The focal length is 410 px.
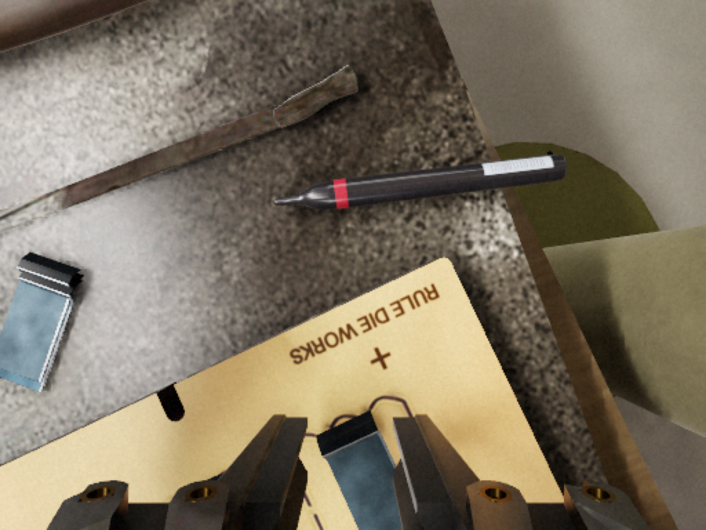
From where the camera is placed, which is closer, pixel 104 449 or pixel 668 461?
pixel 104 449

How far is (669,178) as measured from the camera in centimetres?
117.5

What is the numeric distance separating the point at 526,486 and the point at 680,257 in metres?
0.20

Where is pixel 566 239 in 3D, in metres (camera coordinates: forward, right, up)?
(0.823, 0.426, 0.051)

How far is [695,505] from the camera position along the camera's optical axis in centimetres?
115.3

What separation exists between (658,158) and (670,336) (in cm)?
119.8

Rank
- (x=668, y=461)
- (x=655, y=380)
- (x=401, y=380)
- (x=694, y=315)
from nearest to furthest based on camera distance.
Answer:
(x=401, y=380) < (x=694, y=315) < (x=655, y=380) < (x=668, y=461)

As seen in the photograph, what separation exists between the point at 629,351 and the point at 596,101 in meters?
1.15

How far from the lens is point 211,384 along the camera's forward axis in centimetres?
16.5

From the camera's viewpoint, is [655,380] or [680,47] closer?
[655,380]

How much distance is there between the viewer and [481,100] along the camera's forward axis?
1.19 meters

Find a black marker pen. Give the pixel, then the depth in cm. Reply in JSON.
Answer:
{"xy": [338, 196], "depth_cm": 17.3}

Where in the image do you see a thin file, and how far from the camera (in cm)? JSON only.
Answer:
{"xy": [342, 82], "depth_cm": 17.5}

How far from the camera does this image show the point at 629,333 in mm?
292

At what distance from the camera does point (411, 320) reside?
0.16 meters

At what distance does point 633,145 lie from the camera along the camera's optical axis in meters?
1.18

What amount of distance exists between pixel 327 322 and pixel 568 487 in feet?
0.33

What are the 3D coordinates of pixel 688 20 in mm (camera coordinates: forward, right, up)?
(1185, 966, 704)

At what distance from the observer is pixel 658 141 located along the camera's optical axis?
3.866ft
